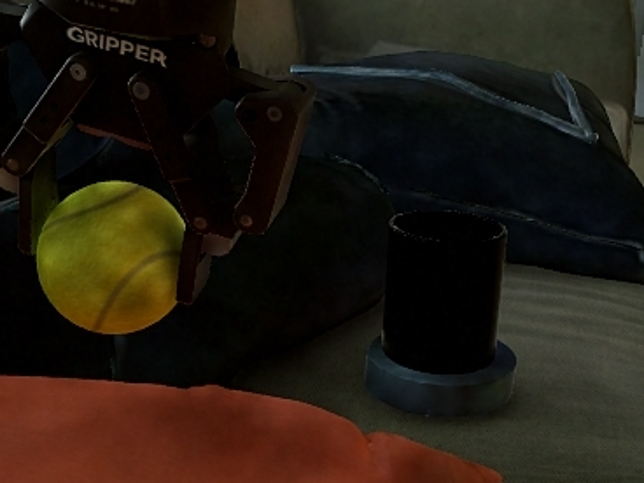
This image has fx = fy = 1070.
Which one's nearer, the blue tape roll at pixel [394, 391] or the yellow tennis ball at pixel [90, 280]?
The yellow tennis ball.
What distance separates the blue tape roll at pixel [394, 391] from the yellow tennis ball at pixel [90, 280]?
0.355 metres.
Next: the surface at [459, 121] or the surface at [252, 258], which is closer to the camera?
The surface at [252, 258].
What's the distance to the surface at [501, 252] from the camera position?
0.729 metres.
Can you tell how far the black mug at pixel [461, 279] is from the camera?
0.714 metres.
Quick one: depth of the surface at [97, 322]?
0.437 metres.
